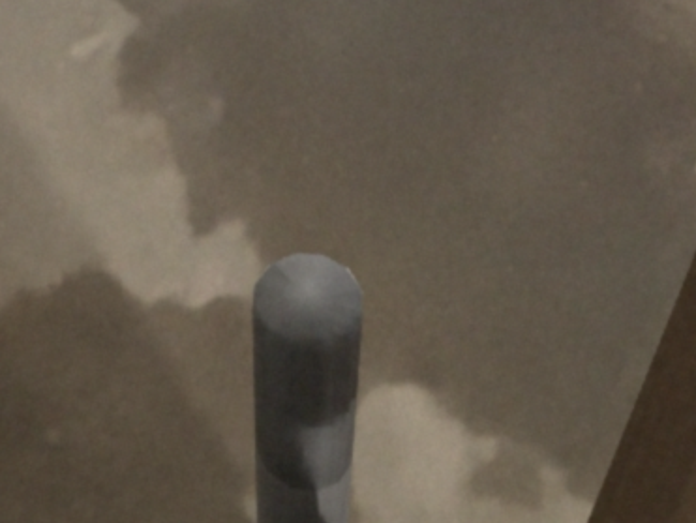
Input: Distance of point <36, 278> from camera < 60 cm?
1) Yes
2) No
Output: 1
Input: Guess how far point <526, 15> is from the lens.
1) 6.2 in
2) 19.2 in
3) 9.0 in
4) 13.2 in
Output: 2
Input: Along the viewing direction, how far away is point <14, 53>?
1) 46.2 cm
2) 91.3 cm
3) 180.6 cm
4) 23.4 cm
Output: 1
